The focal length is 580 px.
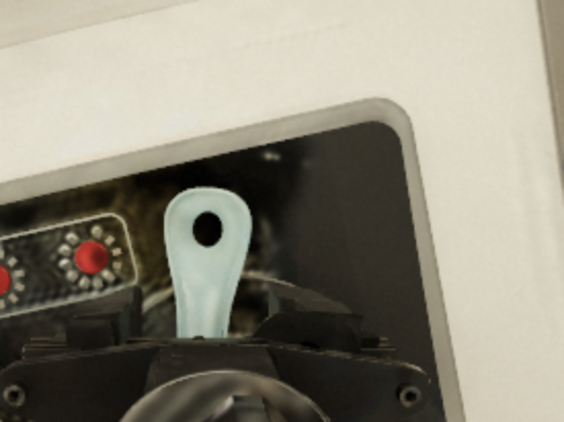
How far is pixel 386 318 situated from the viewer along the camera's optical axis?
0.714ft

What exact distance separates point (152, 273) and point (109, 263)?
1.6 cm

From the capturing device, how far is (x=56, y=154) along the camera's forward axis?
0.657 feet

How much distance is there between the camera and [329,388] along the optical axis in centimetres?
13.3

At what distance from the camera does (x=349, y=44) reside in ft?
0.70

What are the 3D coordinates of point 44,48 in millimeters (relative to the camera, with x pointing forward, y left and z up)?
(197, 86, 57)

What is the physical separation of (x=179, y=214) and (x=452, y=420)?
0.13 m

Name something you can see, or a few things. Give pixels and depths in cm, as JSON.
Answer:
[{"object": "light blue brush", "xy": [212, 283], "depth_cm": 20.3}]

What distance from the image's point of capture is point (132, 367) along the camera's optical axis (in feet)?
0.41

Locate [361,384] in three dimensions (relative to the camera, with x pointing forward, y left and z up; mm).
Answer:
(134, -17, -40)

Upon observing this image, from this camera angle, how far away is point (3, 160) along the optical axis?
19.7cm

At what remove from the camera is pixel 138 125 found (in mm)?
204

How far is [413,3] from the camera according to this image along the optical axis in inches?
8.49
